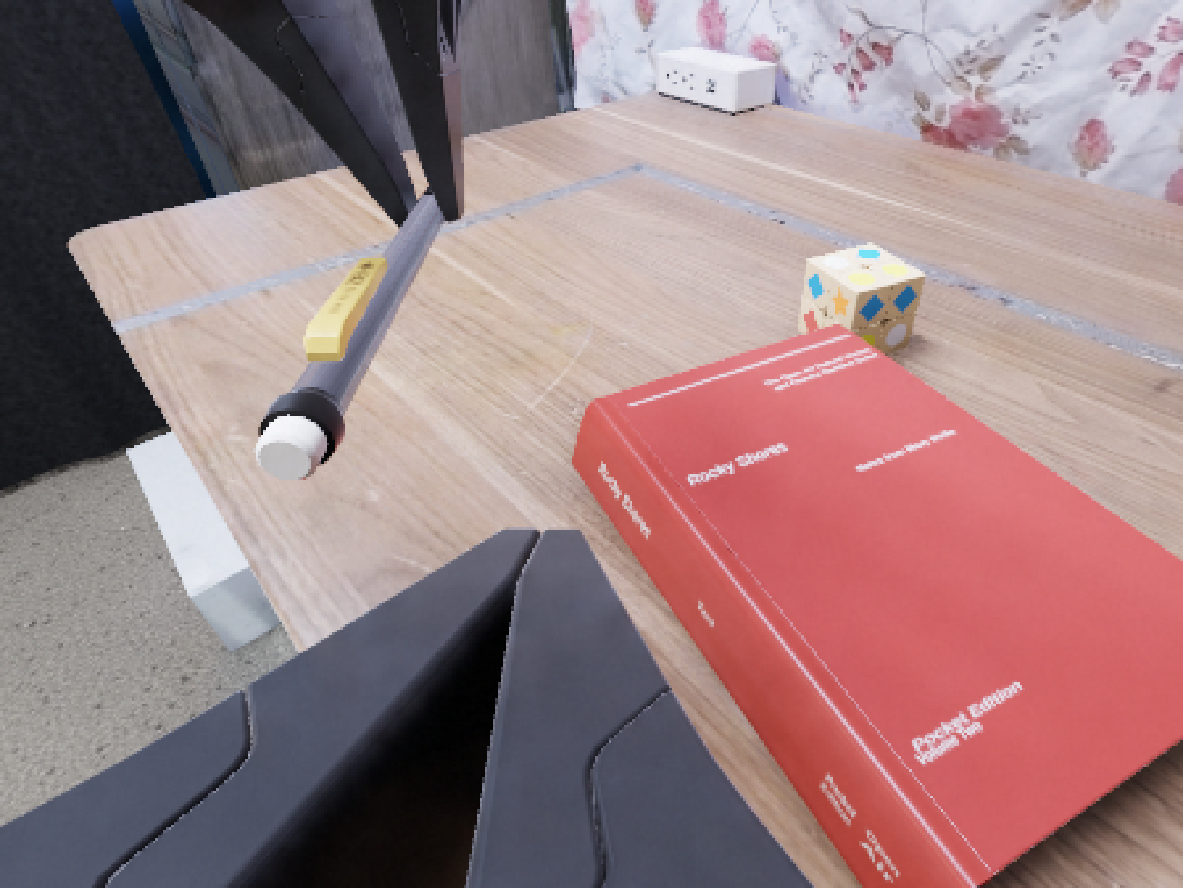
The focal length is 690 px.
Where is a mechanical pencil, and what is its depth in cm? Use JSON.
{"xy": [312, 422], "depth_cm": 9.4}
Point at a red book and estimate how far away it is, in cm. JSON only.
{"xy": [915, 670], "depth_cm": 21.7}
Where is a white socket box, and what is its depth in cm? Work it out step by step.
Position in the image: (702, 83)
Edge pixels: (656, 69), (774, 93)
Size in pixels = sqrt((774 - 656)^2 + (93 - 69)^2) = 120 px
Actual size ≈ 15.7 cm
Depth = focal length * actual size / size in pixels = 690 * 15.7 / 120 = 90.3 cm
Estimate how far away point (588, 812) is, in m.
0.03
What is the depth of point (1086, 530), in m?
0.26
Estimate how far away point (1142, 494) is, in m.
0.33
